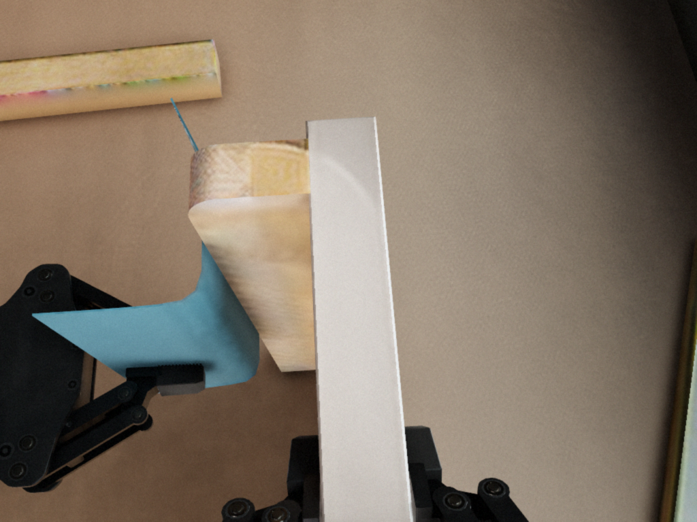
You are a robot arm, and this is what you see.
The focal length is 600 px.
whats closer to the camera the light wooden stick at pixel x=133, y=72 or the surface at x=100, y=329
surface at x=100, y=329
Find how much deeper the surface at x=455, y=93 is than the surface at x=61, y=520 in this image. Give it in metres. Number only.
0.129
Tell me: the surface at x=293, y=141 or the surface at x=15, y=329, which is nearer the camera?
surface at x=293, y=141
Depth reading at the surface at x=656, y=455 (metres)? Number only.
0.382
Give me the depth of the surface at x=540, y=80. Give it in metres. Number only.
0.492
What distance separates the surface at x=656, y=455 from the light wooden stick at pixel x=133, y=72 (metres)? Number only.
0.445
